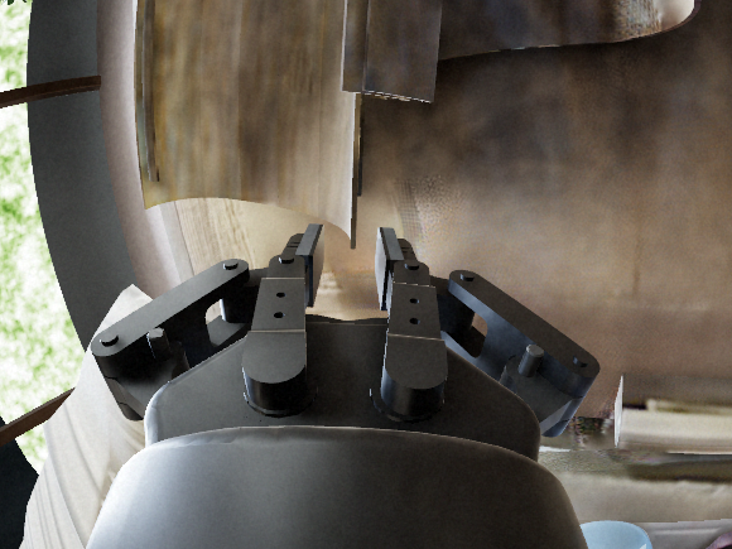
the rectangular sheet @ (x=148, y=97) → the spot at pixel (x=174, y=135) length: 4.3 cm
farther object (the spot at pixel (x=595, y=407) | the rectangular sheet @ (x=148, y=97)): the rectangular sheet @ (x=148, y=97)
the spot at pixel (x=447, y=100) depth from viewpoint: 16.3 cm
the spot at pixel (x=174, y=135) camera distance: 23.4 cm
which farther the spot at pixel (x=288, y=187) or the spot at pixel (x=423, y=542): the spot at pixel (x=288, y=187)
